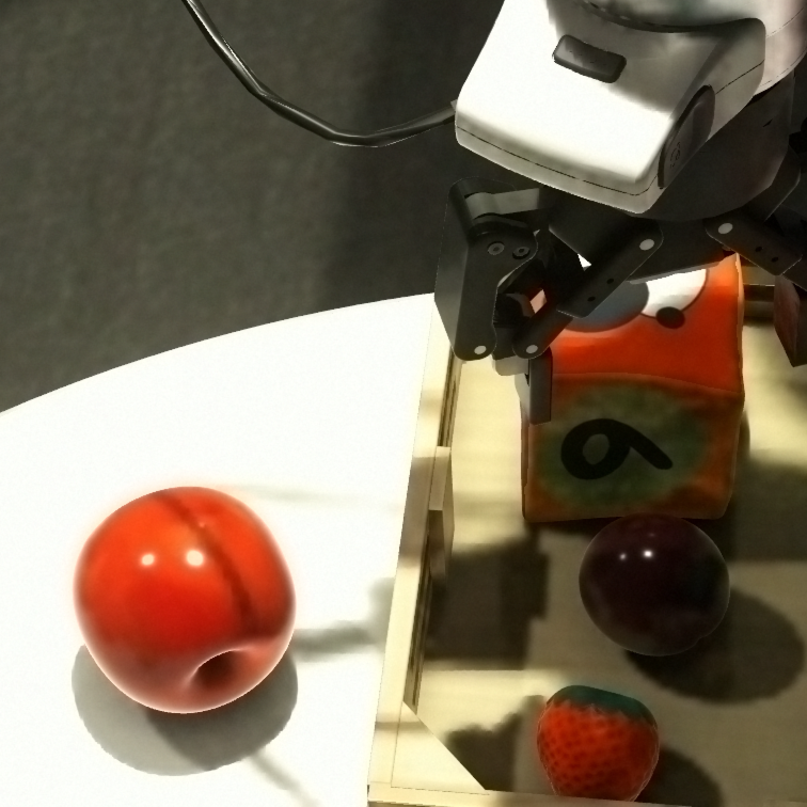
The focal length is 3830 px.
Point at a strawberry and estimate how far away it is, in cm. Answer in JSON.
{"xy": [584, 759], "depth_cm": 131.4}
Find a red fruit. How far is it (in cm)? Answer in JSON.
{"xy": [158, 628], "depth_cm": 132.8}
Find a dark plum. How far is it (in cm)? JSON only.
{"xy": [680, 578], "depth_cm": 134.8}
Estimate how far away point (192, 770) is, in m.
1.363
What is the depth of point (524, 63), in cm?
111.4
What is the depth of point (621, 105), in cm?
110.2
